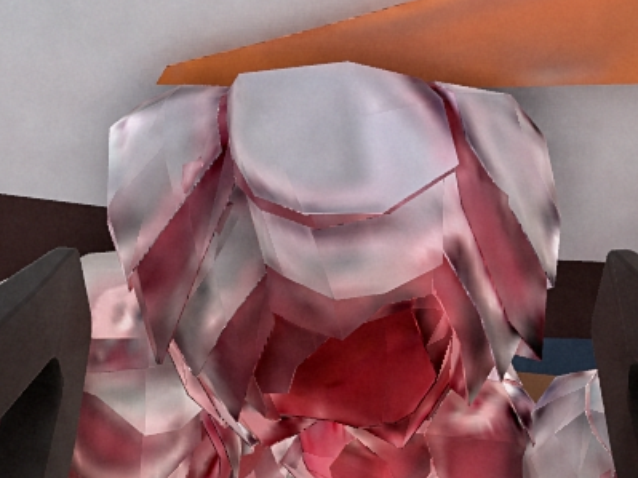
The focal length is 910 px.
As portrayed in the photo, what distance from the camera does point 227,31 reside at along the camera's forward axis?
120 mm

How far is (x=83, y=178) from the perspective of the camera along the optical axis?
137 millimetres

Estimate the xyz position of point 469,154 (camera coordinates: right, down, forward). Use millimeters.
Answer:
(17, -10, 107)

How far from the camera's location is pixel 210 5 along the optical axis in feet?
0.387

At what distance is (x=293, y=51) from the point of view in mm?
119

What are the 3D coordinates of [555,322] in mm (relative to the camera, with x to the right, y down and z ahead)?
(42, 15, 164)

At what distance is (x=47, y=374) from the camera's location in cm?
11.0

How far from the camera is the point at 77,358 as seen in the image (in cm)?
11.7

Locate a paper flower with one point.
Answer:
(296, 304)

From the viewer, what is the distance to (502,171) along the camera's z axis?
0.353ft

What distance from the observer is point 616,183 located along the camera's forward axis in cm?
13.8

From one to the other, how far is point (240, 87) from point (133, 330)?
45 mm
